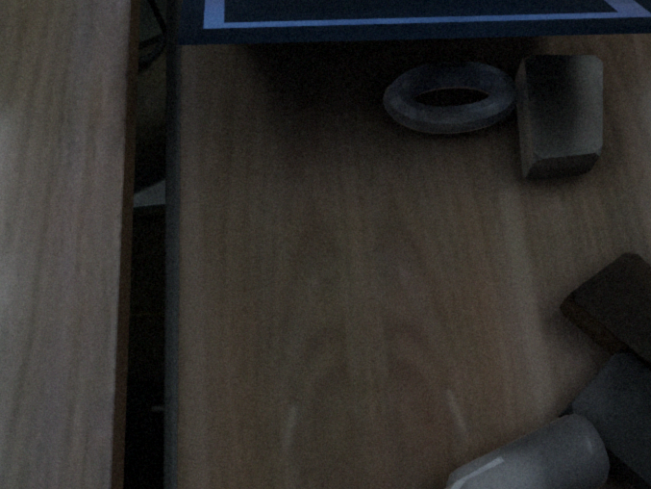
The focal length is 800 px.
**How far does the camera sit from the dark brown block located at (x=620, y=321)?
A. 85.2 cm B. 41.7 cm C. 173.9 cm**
B

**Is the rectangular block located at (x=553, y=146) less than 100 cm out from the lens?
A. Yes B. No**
A

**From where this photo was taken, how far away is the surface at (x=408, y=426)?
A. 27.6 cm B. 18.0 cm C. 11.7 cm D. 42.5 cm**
D

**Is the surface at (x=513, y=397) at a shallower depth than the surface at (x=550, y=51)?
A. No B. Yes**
B

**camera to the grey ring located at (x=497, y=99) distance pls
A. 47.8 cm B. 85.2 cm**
A

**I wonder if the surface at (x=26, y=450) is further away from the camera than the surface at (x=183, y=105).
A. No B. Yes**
A

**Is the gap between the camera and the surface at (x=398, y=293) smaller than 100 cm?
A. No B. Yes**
B

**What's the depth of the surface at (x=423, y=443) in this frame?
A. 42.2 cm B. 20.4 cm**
A

